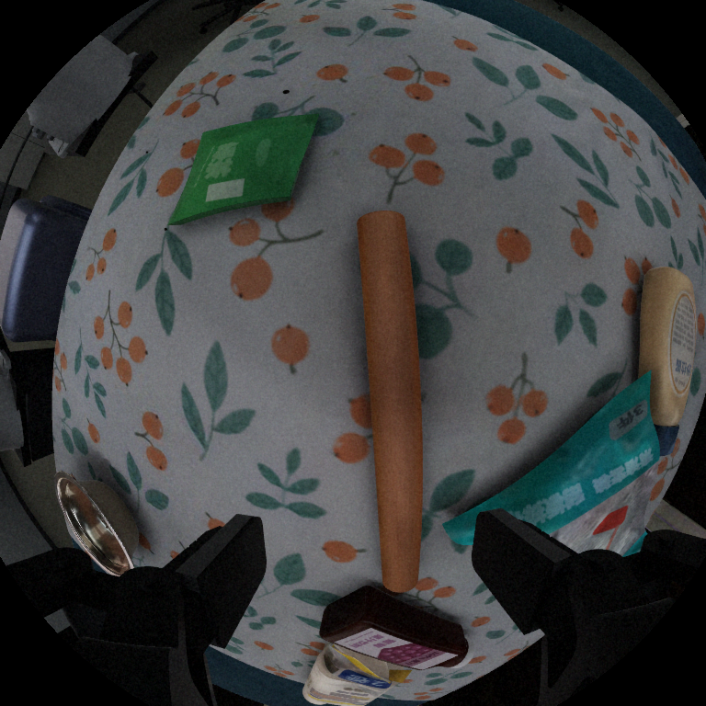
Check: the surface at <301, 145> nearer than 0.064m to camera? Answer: no
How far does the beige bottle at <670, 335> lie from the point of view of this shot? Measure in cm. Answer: 10.3cm
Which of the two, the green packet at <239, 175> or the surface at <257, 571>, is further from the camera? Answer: the green packet at <239, 175>
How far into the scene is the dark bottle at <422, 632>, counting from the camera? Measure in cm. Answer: 13.9cm
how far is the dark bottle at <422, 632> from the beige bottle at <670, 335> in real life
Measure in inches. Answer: 11.4in
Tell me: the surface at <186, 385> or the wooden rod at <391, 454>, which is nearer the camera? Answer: the wooden rod at <391, 454>
